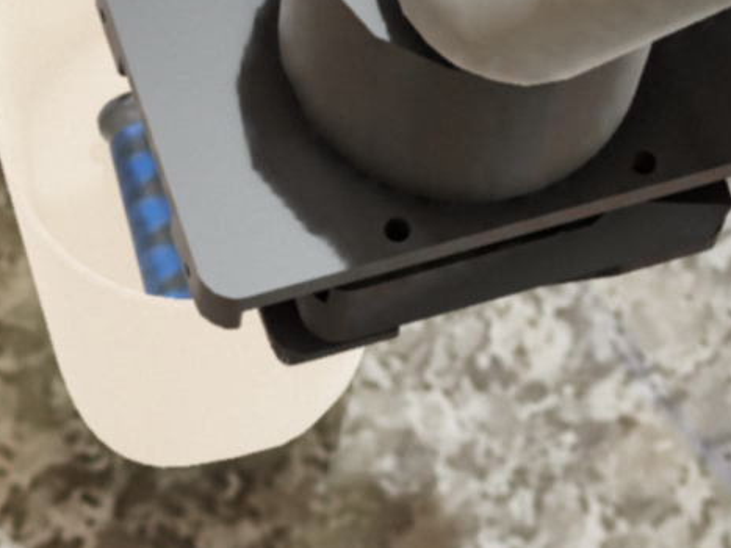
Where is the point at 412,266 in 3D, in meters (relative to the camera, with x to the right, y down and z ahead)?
(0.007, -0.001, 0.541)

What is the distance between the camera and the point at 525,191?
21.23 inches

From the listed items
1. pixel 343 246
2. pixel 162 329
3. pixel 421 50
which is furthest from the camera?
pixel 162 329

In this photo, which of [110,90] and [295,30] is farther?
[110,90]

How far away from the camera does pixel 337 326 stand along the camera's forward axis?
0.55 m

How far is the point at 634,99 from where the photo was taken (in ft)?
1.80

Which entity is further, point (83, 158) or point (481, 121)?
point (83, 158)

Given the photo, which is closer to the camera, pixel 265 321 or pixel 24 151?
pixel 265 321

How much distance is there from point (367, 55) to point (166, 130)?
4.7 centimetres

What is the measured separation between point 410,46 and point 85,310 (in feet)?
0.65

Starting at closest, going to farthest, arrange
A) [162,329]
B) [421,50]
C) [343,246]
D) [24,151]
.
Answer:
[421,50]
[343,246]
[162,329]
[24,151]

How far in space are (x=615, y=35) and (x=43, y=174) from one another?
12.55 inches

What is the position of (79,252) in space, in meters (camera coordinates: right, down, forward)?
(-0.062, -0.005, 0.772)

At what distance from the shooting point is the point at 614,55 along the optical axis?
1.598ft

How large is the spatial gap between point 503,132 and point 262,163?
4.3 cm

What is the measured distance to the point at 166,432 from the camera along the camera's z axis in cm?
73.0

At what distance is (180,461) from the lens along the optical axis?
74.7 centimetres

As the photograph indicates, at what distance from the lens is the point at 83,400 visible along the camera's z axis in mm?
738

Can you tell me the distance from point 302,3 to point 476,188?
1.62 inches

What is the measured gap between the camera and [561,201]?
54.0 cm

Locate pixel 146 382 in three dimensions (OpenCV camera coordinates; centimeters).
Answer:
(-4.4, 2.2, 70.3)

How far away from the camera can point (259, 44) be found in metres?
0.55

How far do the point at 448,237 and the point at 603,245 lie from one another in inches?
1.41
